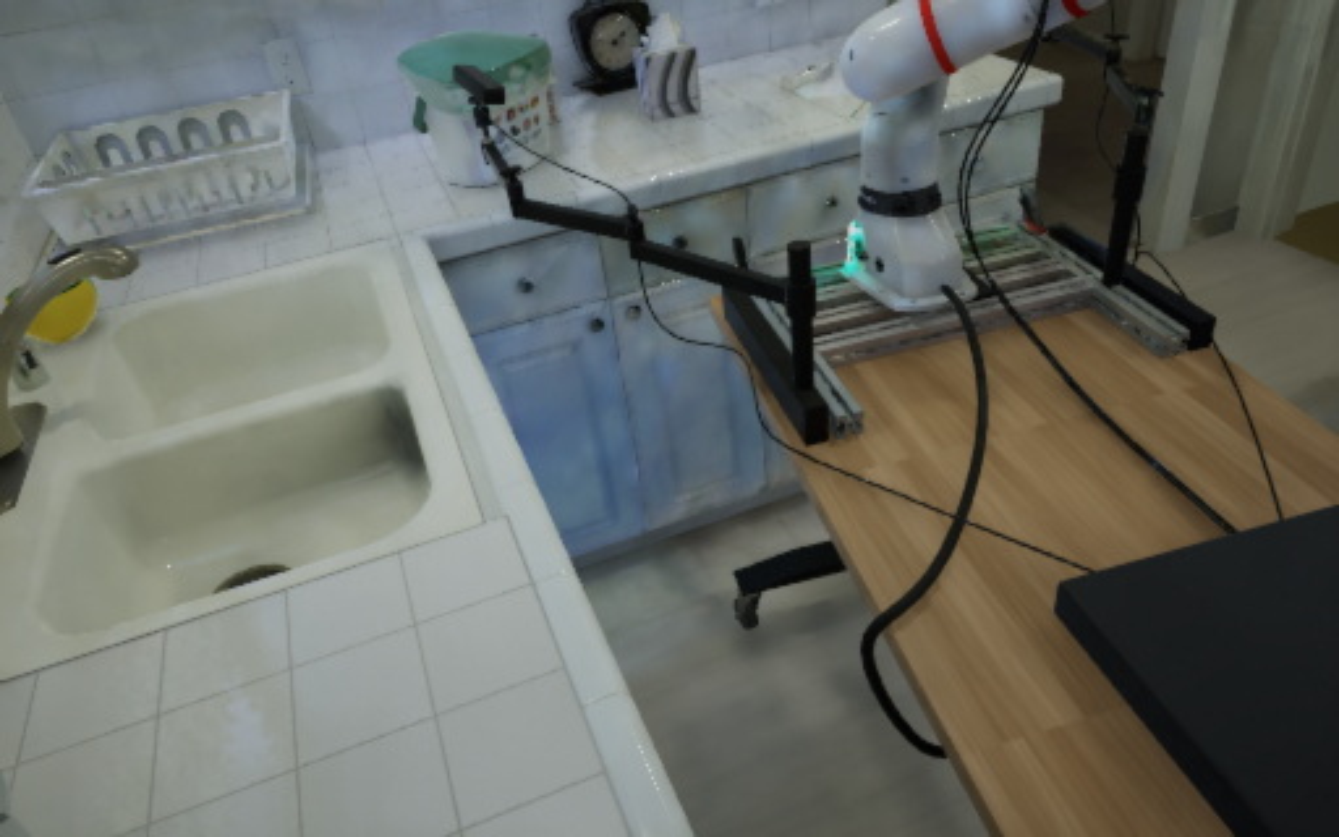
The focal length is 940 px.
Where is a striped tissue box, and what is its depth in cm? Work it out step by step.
Position in the image: (681, 95)
Opposite edges: (664, 50), (672, 117)
Apparent span = √((672 - 664)² + (117 - 50)²) = 67 px
Physical span ≈ 13.4 cm
Distance = focal length · physical span / apparent span = 940 · 13.4 / 67 = 188.0 cm
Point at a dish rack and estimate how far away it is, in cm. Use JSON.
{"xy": [228, 173], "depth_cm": 170.9}
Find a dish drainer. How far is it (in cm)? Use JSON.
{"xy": [286, 205], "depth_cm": 177.6}
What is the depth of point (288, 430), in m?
1.256
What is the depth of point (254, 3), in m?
1.889
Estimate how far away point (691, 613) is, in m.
2.081
